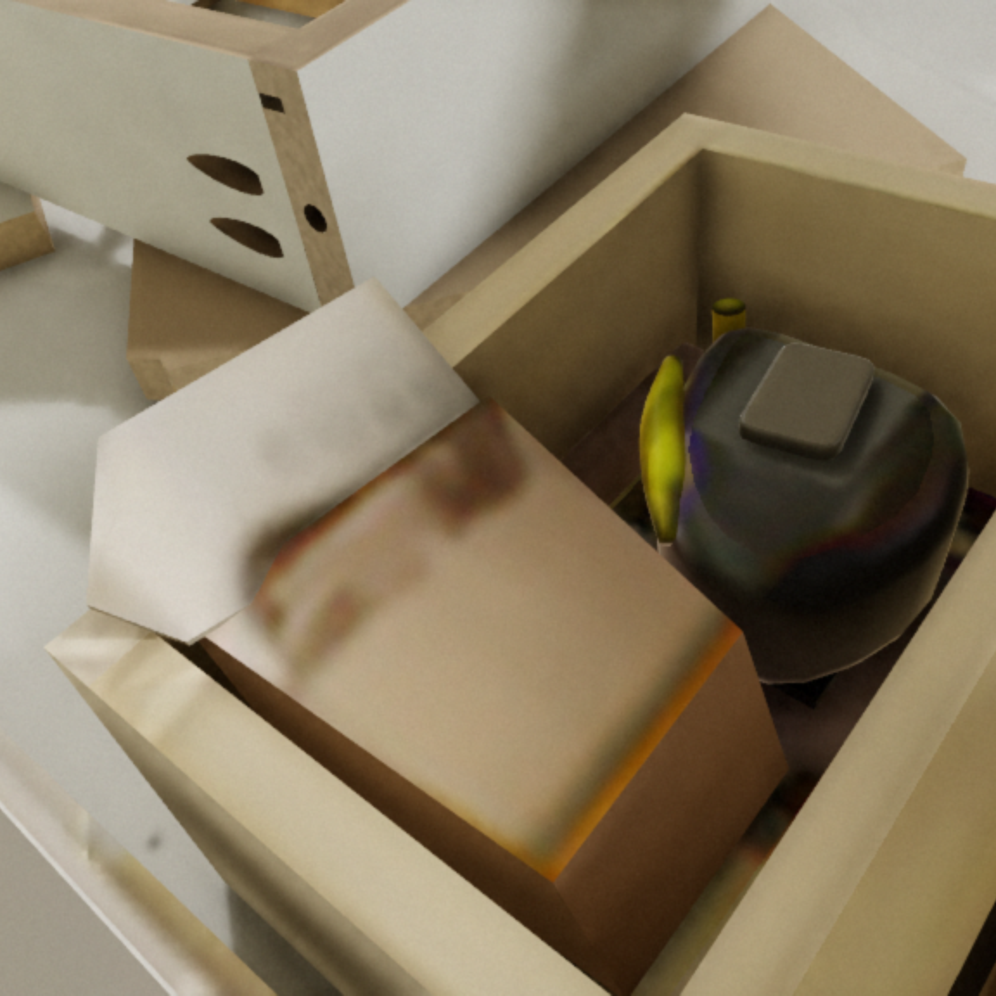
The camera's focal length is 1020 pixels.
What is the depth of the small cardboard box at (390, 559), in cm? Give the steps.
True size ≈ 11.8 cm
Opposite edges: (168, 396), (750, 822)
Apparent size = √((750 − 168)² + (822 − 396)²) = 721 px
Depth = focal length × true size / apparent size = 1020 × 11.8 / 721 = 16.7 cm
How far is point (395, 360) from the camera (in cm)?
17.8
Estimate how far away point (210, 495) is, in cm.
15.9
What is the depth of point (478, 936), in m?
0.11
